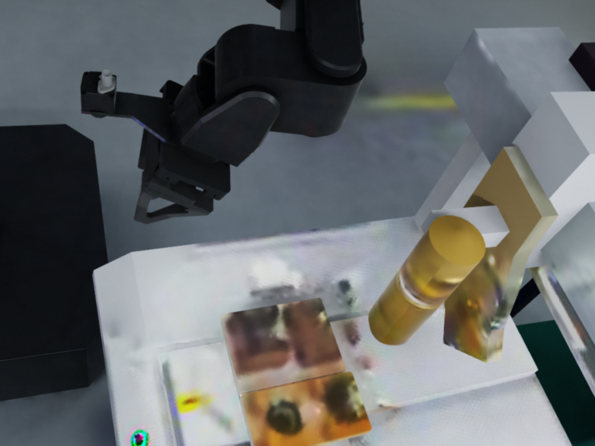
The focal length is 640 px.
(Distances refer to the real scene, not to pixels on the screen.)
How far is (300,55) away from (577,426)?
4.484 feet

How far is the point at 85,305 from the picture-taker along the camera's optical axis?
4.302 ft

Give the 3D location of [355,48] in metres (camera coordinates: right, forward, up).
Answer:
(0.044, 0.483, 0.133)

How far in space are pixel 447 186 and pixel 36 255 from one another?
87.4 cm

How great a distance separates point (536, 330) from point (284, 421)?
3.490ft

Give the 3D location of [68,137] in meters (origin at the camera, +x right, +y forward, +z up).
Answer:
(-0.561, 1.543, 0.209)

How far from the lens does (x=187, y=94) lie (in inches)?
19.55

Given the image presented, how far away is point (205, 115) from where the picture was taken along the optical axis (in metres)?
0.48

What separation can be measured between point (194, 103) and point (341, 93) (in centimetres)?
11.4

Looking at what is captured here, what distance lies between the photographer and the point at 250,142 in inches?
19.77

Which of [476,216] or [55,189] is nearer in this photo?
[476,216]

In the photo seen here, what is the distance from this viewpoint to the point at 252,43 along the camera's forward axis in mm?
475

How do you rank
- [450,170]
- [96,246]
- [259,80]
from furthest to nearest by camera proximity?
[96,246] → [450,170] → [259,80]

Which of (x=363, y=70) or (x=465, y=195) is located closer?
(x=363, y=70)

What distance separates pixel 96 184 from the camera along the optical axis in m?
1.49

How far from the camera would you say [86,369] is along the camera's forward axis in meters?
1.34

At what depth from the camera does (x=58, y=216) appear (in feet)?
4.64

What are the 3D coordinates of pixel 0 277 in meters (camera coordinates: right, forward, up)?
(-0.613, 1.301, -0.112)

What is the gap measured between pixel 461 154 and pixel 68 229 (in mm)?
884

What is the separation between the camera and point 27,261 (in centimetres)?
133.5

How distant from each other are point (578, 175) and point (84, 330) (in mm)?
999

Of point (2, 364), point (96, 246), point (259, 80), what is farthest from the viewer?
point (96, 246)

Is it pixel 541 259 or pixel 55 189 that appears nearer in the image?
pixel 541 259
